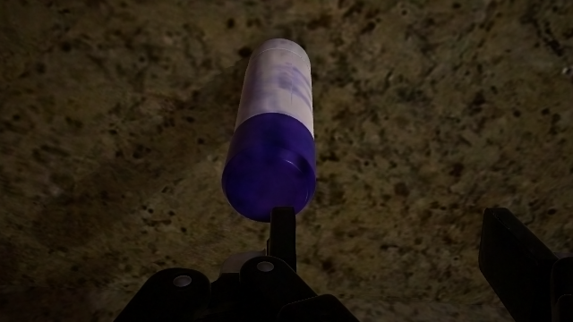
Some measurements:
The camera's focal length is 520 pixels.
With the gripper as reference, the white bottle seen at (287, 92) sits to the left.
Straight-line range from the fingertips to point (48, 275): 31.1 cm.
Counting only the direction the gripper points, the white bottle seen at (287, 92) is ahead of the jaw tips by 7.2 cm.
Measured from the fingertips, point (149, 169) is 20.2 cm away.
In the wrist camera frame, the gripper points at the white bottle seen at (287, 92) by going up.
